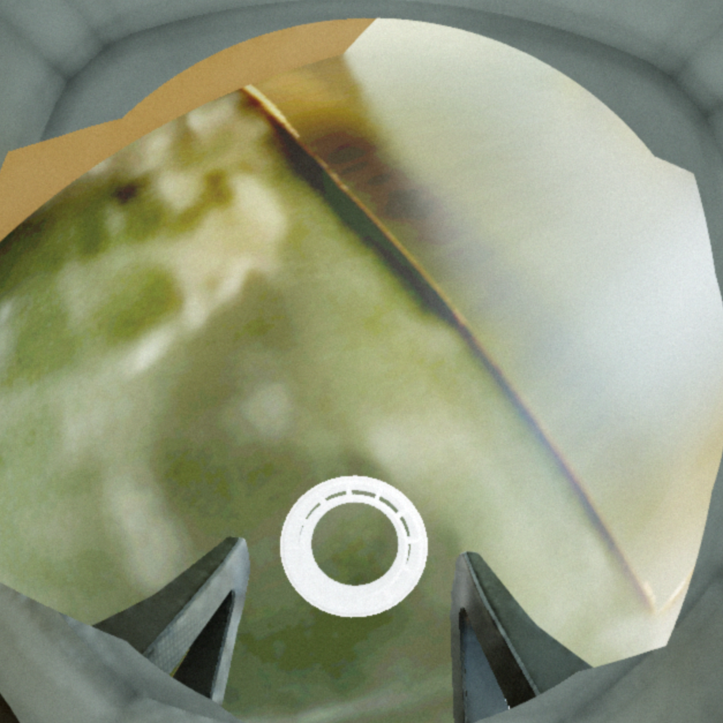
[request] What's the depth to the white tape roll seen at 347,601?
a: 0.09 m
b: 0.18 m
c: 0.38 m
[reply] a
[request] Is the point at 287,30 set back farther from the camera than the point at 332,45?
a: No
b: Yes
[reply] a
[request] Please tell me the depth of the point at 332,610 as seen from the camera.
a: 0.14 m
b: 0.24 m
c: 0.04 m
d: 0.08 m
[reply] d
[request] Estimate how far from the lens the point at 349,22 is.
a: 0.18 m
b: 0.40 m
[reply] a
